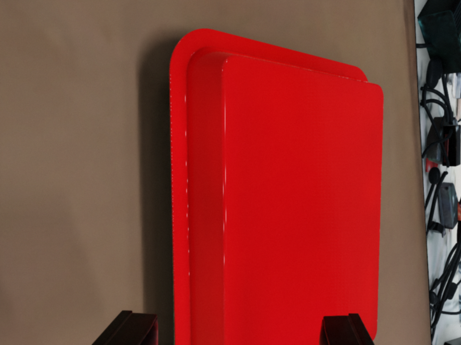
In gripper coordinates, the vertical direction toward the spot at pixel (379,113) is up.
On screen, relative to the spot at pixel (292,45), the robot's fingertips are lower.
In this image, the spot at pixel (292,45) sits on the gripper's right.
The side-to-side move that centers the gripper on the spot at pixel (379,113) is 12.8 cm to the right.
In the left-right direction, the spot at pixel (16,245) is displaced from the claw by 14.5 cm to the left.
